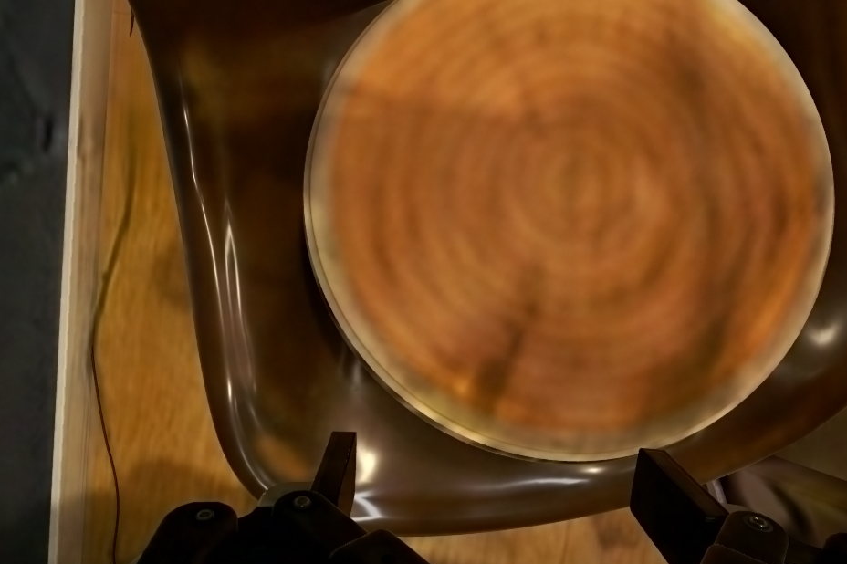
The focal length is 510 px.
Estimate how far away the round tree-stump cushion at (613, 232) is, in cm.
31.7
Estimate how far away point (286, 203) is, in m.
0.385
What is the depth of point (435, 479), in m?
0.403
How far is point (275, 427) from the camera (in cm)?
37.4
